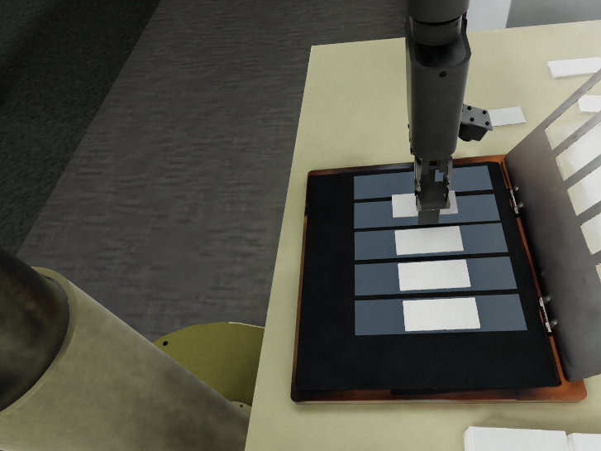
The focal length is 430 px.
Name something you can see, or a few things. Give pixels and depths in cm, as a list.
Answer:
- blue-grey rectangular strip [385,239]: 50.0 cm

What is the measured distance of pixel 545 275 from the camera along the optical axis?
0.42 m

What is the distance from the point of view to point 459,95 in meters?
0.33

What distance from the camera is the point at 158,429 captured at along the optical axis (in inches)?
20.23

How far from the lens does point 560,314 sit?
388mm

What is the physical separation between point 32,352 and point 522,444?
1.319ft

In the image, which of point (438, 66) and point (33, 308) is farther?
point (33, 308)

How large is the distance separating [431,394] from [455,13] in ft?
1.05

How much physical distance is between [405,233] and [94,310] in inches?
13.38

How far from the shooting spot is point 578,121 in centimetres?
56.5

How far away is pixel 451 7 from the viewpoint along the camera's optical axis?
29.8 centimetres

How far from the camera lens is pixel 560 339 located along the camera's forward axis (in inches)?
14.98

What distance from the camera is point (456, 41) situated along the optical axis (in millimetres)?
323

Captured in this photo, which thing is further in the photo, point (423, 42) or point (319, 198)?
point (319, 198)

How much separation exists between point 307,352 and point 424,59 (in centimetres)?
29.5

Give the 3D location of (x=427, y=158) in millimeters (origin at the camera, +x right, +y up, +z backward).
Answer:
(115, 60, -379)

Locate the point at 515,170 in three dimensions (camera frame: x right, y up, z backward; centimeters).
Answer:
(26.2, 6.7, -50.4)

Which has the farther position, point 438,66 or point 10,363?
point 10,363
